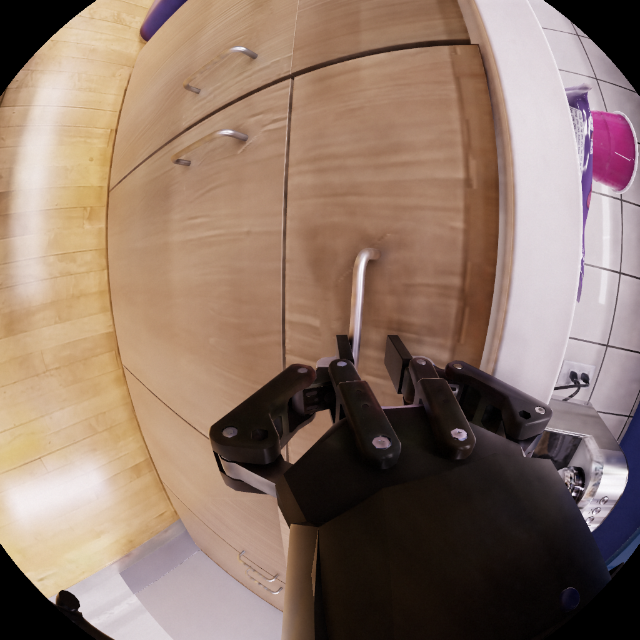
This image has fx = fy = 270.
- Need depth of the cabinet door at 220,546 from the camera. Use m.
- It's 0.555 metres away.
- Compared with pixel 300,450, is pixel 195,438 farther from the camera?
- yep
- how far pixel 322,297 from the cabinet door at 220,546
Use m.
- Just about 0.825 metres.
- What's the depth of pixel 527,177 in this frame, in m?
- 0.087 metres from the camera.
- How do pixel 248,384 and pixel 322,297 compare, which is closer to the camera?
- That would be pixel 322,297.
- How far into the scene is pixel 503,368, counting from the camera, in m?
- The camera is 0.113 metres from pixel 503,368.
- What distance separates pixel 194,582 from the camera, in m?
- Approximately 0.612 metres.
